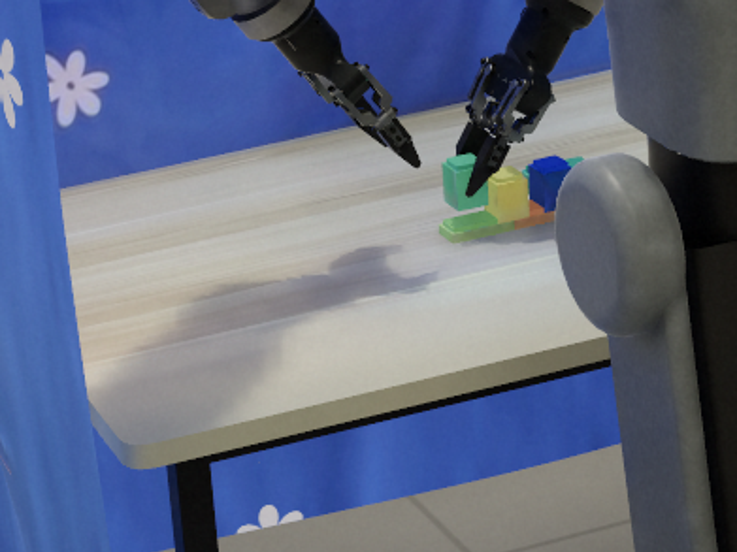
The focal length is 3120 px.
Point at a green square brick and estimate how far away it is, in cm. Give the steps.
Location: (458, 181)
Edge pixels: (463, 154), (466, 208)
Size in pixels = sqrt((466 - 463)^2 + (208 - 154)^2) = 54 px
Actual size: about 5.0 cm
Distance from the camera = focal length * actual size / size in pixels = 3120 * 5.0 / 54 = 288.9 cm
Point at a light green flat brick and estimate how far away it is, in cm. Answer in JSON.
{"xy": [475, 221], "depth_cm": 289.1}
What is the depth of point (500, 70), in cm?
287.4
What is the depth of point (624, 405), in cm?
250.0
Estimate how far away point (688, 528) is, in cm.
243.9
